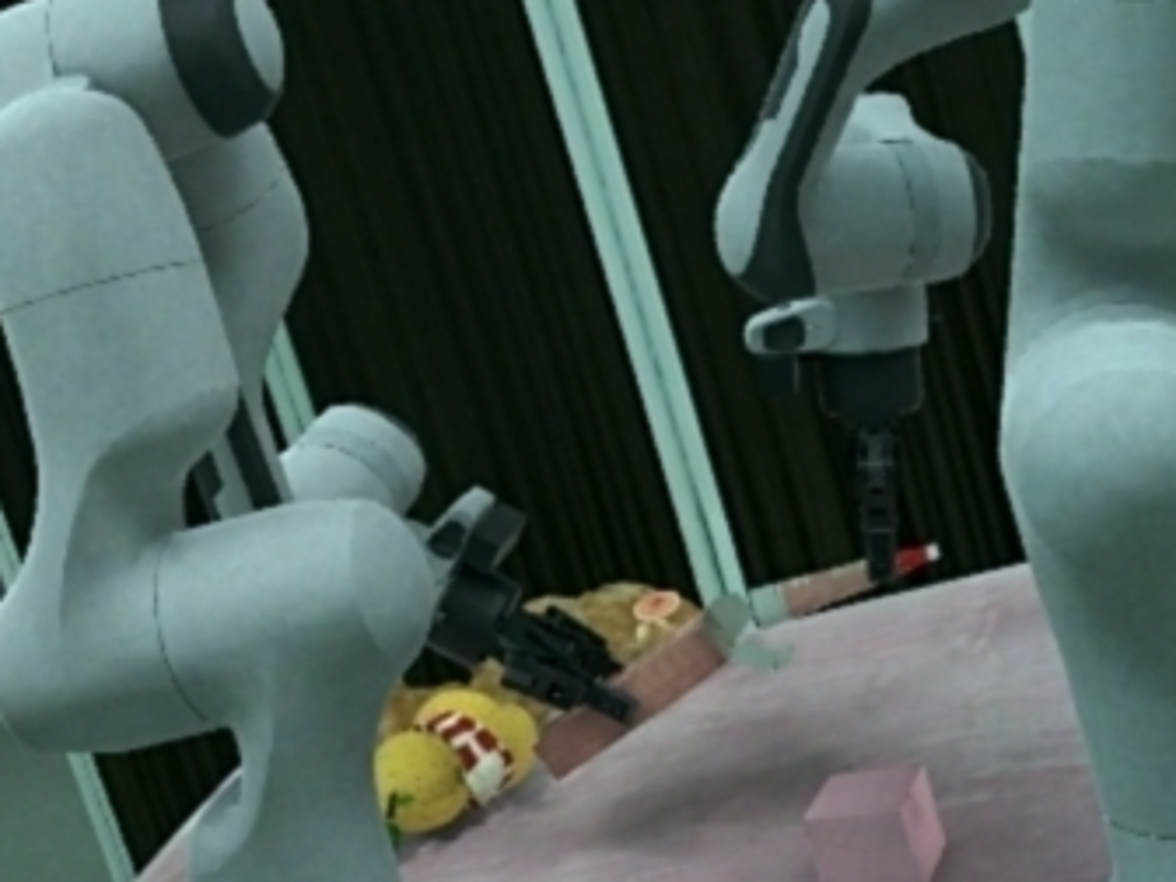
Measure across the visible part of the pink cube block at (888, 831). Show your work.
Real size ≈ 9.8 cm
Endpoints: (808, 842), (940, 824)
Size in pixels = √((940 − 808)² + (842 − 824)²) = 133 px
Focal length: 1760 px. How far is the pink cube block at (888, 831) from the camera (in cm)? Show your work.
Distance = focal length × real size / size in pixels = 1760 × 9.8 / 133 = 129.7 cm
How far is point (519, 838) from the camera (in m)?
1.50
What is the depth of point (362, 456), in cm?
127.9
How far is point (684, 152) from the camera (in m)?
2.20
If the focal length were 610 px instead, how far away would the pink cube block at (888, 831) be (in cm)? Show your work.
Distance = focal length × real size / size in pixels = 610 × 9.8 / 133 = 44.9 cm
